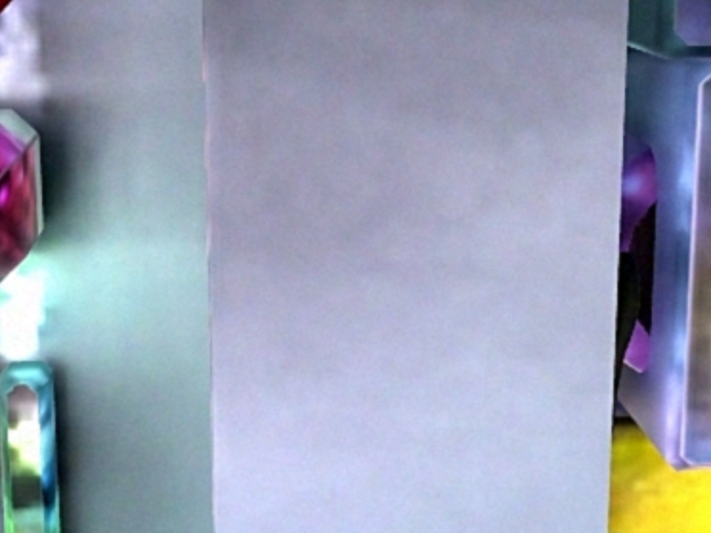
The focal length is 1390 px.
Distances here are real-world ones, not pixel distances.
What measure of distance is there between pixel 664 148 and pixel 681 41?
0.049 feet

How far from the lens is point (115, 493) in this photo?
0.241 m

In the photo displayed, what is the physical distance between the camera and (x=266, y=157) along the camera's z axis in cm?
16.0

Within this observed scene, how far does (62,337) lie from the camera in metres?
0.233

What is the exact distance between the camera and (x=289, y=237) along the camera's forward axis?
16.3cm

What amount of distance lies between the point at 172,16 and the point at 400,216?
7.5 cm

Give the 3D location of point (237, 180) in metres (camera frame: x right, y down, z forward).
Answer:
(-0.013, -0.010, 0.161)

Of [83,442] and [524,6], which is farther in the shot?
[83,442]

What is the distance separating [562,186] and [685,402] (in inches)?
1.49

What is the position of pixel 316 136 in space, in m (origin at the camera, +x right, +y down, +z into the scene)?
(-0.004, -0.015, 0.160)

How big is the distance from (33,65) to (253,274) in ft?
0.252

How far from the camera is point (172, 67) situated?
22.3cm

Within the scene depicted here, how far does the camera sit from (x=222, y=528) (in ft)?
0.562

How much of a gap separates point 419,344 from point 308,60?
3.7cm

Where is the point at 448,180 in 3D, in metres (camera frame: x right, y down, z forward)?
(0.011, -0.010, 0.163)

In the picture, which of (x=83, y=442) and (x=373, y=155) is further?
(x=83, y=442)

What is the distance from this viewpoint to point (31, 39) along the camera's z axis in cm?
22.0

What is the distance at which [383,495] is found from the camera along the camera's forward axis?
0.564ft

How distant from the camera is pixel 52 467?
0.765 ft

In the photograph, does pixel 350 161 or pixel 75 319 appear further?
pixel 75 319
